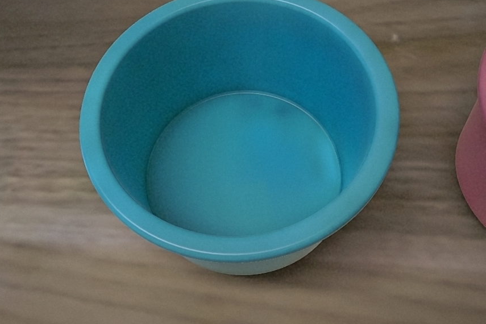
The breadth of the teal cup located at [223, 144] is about 7.2 centimeters.
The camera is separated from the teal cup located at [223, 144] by 15.6 centimeters.
